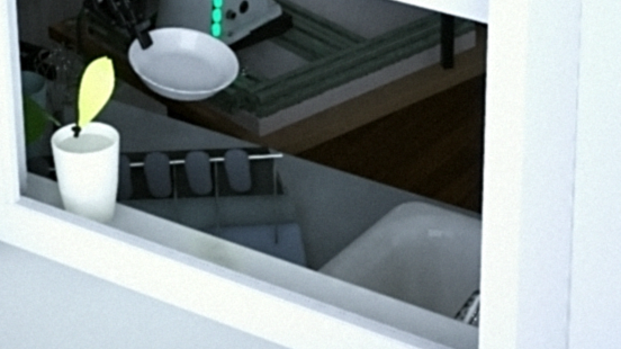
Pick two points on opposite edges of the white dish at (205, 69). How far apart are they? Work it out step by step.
Real span ≈ 15.1 cm
Edges: (131, 64), (238, 64)
Span in pixels = 238 − 131 = 107 px
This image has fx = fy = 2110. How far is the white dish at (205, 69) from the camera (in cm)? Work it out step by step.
Depth = focal length × real span ÷ span in pixels = 2110 × 15.1 ÷ 107 = 297.8 cm
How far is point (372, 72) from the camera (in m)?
3.55
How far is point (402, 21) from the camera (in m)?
3.72
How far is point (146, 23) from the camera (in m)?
2.97
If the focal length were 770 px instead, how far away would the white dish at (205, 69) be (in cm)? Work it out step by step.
Depth = focal length × real span ÷ span in pixels = 770 × 15.1 ÷ 107 = 108.7 cm
